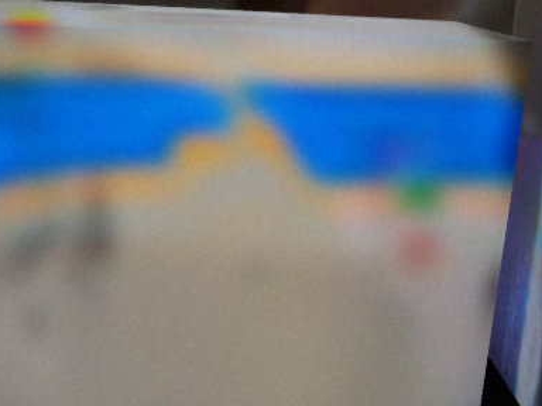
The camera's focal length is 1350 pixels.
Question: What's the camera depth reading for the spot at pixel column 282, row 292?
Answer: about 32.1 cm

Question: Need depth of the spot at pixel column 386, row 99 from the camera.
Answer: about 30.4 cm

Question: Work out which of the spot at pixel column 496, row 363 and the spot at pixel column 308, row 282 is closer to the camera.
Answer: the spot at pixel column 308, row 282

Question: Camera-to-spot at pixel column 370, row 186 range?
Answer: about 31.2 cm

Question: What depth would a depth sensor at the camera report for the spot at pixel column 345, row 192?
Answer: about 31.2 cm

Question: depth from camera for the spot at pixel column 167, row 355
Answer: about 32.5 cm

